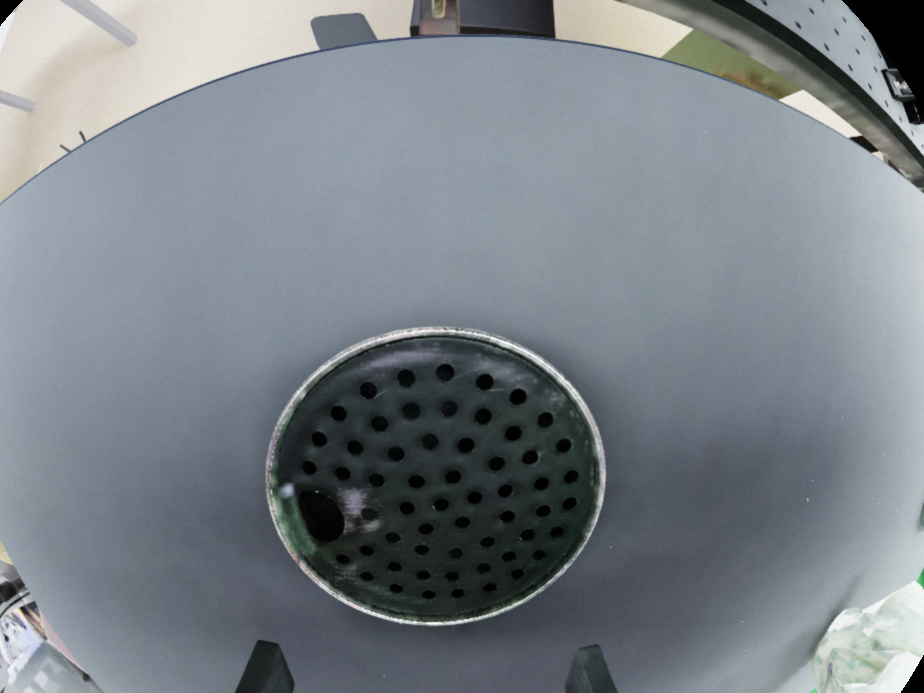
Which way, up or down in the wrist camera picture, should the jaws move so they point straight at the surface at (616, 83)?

up

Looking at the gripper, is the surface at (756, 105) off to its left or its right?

right

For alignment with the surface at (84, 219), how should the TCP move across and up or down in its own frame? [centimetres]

14.4 cm to the left / 14.5 cm up

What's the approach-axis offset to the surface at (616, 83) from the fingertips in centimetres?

4.1 cm

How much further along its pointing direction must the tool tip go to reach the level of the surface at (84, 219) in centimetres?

3.8 cm

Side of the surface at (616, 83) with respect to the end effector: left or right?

right

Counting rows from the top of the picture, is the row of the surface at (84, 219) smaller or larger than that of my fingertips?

smaller

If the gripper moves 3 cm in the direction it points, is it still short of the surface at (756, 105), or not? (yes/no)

yes

